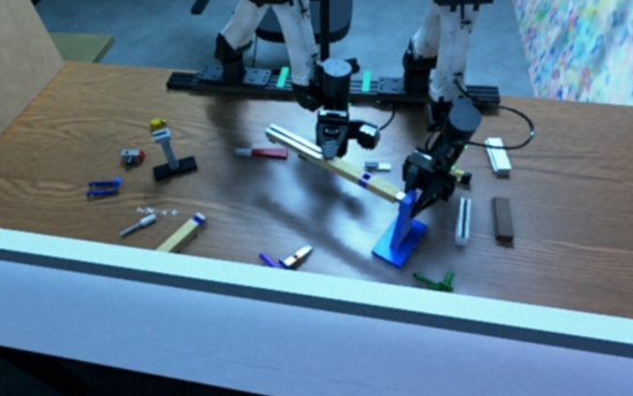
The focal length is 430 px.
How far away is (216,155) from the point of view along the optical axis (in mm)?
1054

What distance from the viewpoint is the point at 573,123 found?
1096mm

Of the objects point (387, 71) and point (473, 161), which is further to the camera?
point (387, 71)

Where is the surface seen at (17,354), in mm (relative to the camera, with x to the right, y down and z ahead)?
(-771, 404, 1103)

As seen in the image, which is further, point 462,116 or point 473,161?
point 473,161

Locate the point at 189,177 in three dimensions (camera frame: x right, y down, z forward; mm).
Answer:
(-301, -50, 1011)

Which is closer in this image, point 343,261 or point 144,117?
point 343,261

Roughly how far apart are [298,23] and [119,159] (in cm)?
55.4

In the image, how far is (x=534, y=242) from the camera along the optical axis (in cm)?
87.6

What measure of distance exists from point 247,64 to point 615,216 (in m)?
2.145

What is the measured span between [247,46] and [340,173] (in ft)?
1.610

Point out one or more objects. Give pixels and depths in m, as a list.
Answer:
- blue stand (406, 231): 0.857 m
- dark brown wooden bar (503, 215): 0.895 m
- white rectangular bar (503, 167): 0.980 m

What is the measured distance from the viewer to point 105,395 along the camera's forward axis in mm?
1412

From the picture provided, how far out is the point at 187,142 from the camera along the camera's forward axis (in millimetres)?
1087

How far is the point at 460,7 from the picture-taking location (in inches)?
29.12

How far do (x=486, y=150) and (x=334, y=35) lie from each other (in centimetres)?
110.9

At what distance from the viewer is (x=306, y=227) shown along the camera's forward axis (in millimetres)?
912

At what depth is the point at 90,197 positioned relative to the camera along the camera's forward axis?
97.9cm
